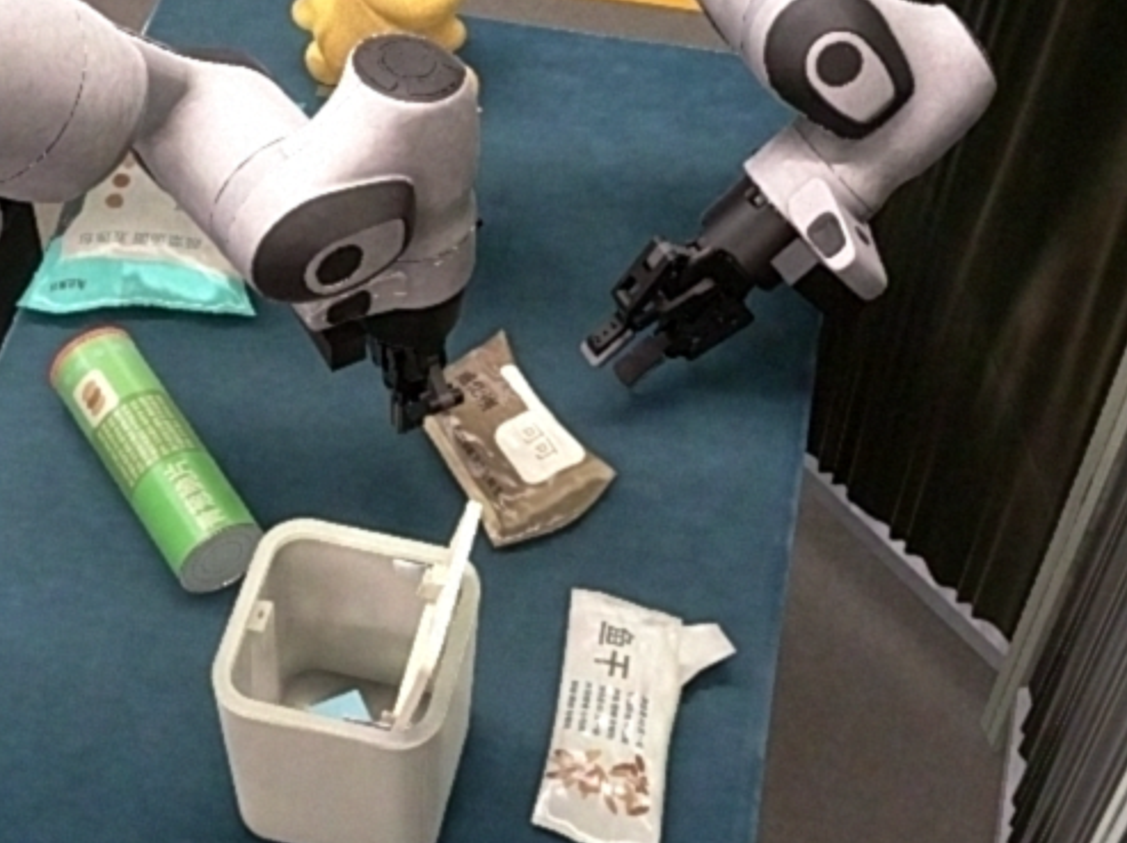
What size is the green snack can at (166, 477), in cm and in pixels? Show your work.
Actual size ≈ 21.0 cm
Opposite edges: (77, 347), (237, 580)
Apparent size = √((237 - 77)² + (580 - 347)²) = 283 px
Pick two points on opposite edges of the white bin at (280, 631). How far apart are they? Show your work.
Actual size ≈ 16.5 cm
Opposite edges: (212, 666), (470, 687)
Apparent size = √((470 - 212)² + (687 - 666)²) = 259 px
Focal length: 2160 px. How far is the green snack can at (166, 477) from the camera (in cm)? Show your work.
Depth = focal length × actual size / apparent size = 2160 × 21.0 / 283 = 160.3 cm
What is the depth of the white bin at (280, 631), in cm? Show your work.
Depth = focal length × actual size / apparent size = 2160 × 16.5 / 259 = 137.6 cm
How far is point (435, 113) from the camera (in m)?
1.27
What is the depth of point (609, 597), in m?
1.50
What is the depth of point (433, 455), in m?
1.59
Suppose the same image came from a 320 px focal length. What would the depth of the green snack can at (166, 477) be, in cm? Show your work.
Depth = focal length × actual size / apparent size = 320 × 21.0 / 283 = 23.7 cm
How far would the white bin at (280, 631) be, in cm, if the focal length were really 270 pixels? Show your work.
Depth = focal length × actual size / apparent size = 270 × 16.5 / 259 = 17.2 cm
